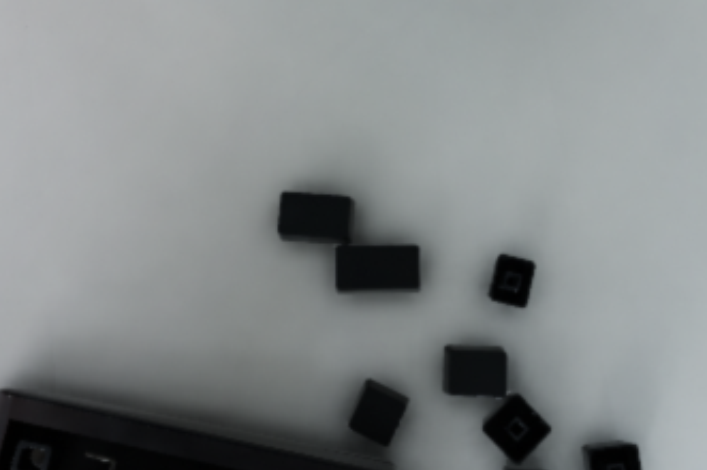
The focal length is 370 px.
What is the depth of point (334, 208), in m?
0.133
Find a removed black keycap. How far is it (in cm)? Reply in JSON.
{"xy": [376, 276], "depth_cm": 13.2}
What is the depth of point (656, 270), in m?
0.142
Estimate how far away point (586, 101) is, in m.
0.147
